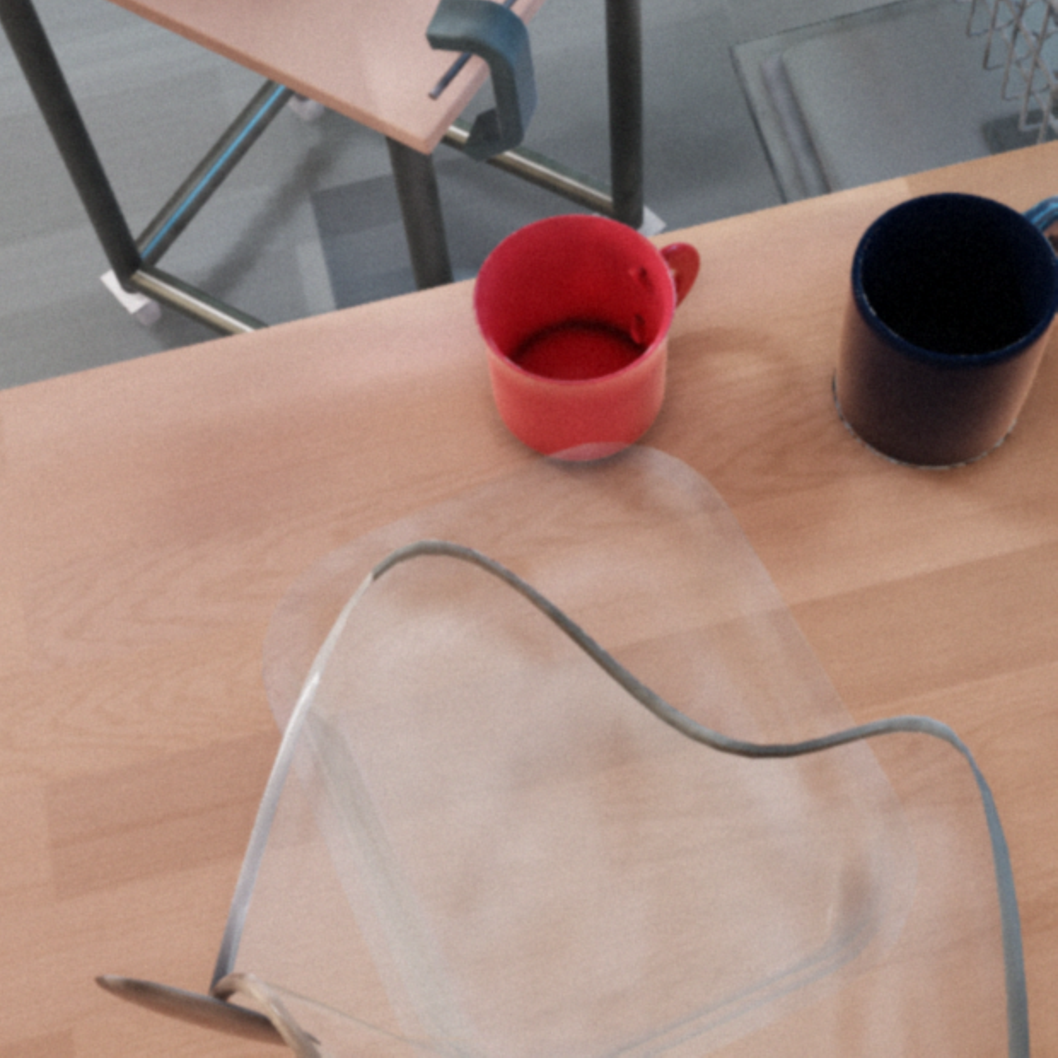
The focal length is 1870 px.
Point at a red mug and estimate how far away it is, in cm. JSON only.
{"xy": [586, 311], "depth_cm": 88.2}
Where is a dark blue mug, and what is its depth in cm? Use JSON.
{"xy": [935, 263], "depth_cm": 83.3}
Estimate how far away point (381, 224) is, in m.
2.051
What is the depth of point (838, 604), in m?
0.806
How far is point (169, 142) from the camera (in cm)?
214.0
